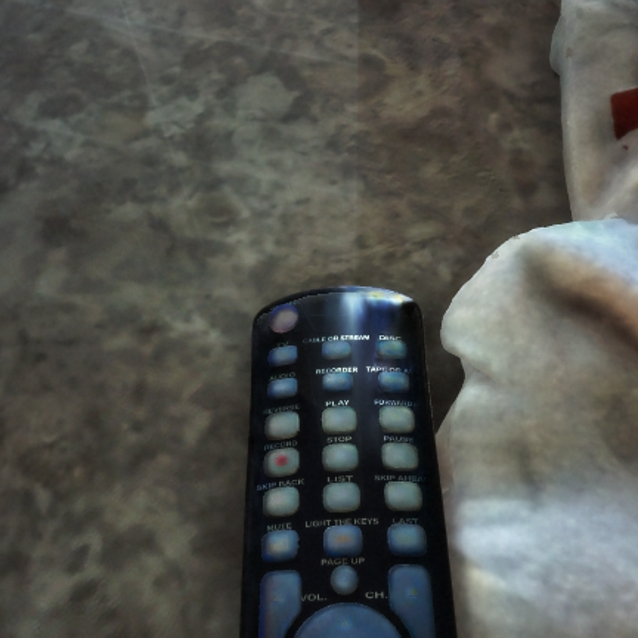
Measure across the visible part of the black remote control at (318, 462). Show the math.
True size ≈ 4.8 cm
Edges: (247, 462), (438, 462)
Size in pixels = 438 - 247 = 191 px
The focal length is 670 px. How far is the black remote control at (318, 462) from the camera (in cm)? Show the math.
Depth = focal length × true size / size in pixels = 670 × 4.8 / 191 = 16.8 cm
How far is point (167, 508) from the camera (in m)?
0.182
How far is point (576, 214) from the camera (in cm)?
21.9
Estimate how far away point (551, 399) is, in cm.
16.7
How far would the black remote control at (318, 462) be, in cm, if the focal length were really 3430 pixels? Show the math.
Depth = focal length × true size / size in pixels = 3430 × 4.8 / 191 = 86.2 cm
